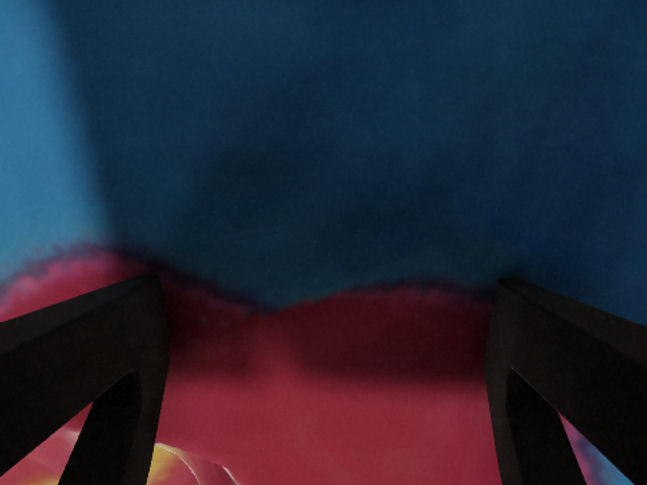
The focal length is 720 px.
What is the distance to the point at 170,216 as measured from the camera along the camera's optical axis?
9.5 centimetres

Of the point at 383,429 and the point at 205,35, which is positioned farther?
the point at 383,429

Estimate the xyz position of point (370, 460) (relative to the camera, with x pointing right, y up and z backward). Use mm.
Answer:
(7, -35, -115)

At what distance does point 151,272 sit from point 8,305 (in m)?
0.024

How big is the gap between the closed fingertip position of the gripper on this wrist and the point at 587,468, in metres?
0.051

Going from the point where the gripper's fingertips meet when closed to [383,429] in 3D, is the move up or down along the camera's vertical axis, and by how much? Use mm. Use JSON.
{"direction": "down", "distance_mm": 19}

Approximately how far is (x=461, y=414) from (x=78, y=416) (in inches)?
2.39

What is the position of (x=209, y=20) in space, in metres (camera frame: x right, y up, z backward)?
(-0.012, 0.024, -0.079)

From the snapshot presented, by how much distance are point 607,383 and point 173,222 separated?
0.191 ft

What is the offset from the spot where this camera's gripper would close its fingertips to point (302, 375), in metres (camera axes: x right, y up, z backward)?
(-0.003, -0.010, -0.004)

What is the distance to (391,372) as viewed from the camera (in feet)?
0.347

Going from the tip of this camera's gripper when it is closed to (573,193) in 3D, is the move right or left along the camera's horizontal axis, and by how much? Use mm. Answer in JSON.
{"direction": "right", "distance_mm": 30}

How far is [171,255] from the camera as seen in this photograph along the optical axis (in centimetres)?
9.8

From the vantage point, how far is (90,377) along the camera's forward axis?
2.94 inches

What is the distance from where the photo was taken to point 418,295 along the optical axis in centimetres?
9.7

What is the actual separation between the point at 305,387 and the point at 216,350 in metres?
0.015

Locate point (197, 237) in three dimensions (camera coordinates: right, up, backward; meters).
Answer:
(-0.017, 0.001, -0.096)

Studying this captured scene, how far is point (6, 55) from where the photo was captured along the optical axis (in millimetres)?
84

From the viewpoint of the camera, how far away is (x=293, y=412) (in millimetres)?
112

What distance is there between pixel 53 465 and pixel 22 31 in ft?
0.457

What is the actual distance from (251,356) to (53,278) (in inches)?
1.19

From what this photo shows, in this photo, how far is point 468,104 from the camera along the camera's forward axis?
0.079m

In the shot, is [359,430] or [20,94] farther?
[359,430]

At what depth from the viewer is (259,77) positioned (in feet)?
0.267

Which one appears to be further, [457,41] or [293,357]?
[293,357]
